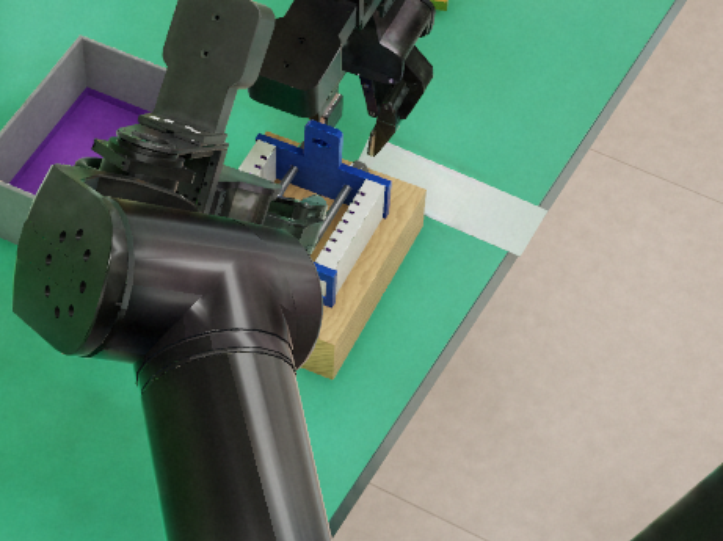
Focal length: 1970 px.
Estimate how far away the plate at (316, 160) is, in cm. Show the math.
Physical size ≈ 10.0 cm
Edges: (257, 135), (391, 184)
Size in pixels = √((391 − 257)² + (184 − 135)²) = 143 px
Depth = focal length × physical size ÷ size in pixels = 1970 × 10.0 ÷ 143 = 137.8 cm
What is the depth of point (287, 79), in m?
1.18
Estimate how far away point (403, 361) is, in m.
1.32
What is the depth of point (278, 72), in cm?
118.4
